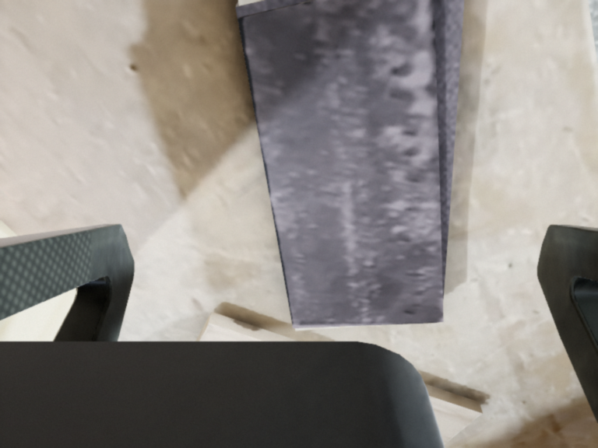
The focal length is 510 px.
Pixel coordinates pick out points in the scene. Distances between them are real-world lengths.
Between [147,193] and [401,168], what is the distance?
0.099 meters

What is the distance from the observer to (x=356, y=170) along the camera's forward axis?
0.588 ft

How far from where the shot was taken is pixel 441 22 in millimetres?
152

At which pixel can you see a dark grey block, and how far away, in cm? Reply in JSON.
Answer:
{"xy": [376, 256], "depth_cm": 20.3}

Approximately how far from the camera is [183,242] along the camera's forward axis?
0.216 meters

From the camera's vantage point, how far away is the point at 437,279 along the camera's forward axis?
20.9cm

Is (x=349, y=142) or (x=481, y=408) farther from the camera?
(x=481, y=408)

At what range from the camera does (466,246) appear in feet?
0.711

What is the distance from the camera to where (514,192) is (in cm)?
20.0

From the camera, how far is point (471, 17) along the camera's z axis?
0.161m

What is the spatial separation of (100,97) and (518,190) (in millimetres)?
160

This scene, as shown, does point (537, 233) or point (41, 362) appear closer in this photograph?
point (41, 362)

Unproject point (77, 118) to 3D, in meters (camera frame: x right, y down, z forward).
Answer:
(-0.080, -0.038, 0.183)

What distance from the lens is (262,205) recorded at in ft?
0.672

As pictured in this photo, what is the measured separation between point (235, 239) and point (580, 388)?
0.675 feet

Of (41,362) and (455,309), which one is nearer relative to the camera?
(41,362)

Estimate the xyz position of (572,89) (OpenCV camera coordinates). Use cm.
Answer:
(9.4, -4.6, 17.5)

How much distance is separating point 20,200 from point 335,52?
0.457 feet
